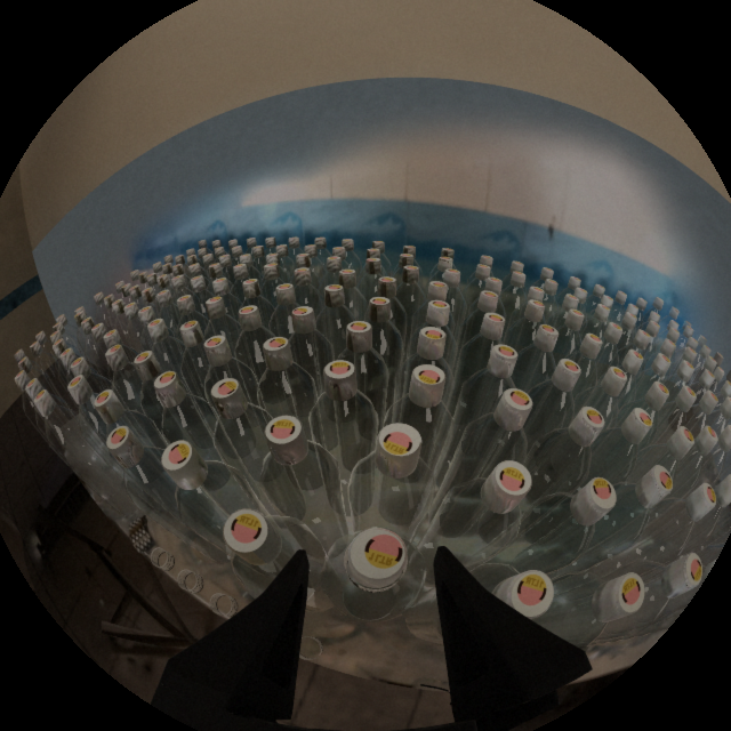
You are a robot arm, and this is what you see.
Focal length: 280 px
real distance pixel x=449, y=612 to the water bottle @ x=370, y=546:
5 cm
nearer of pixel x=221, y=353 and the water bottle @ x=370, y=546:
The water bottle @ x=370, y=546
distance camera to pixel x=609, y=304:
41 cm
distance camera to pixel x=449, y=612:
7 cm
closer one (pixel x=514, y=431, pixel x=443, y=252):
Pixel x=514, y=431
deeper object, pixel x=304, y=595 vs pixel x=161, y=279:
Pixel x=161, y=279
